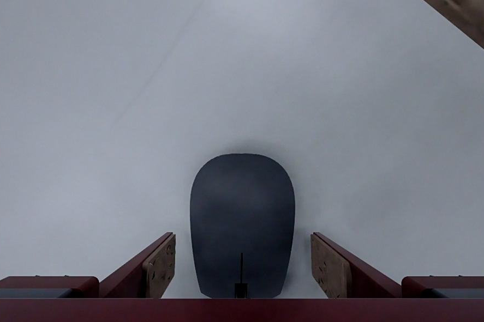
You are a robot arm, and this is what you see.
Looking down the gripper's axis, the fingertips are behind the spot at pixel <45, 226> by 6 cm.
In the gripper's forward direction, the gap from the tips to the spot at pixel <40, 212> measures 5 cm.
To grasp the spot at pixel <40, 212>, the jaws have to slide left.
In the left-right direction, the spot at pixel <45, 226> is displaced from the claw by 16 cm left.
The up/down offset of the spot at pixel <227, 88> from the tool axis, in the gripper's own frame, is 10 cm up.
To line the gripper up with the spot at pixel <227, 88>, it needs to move 1 cm left.
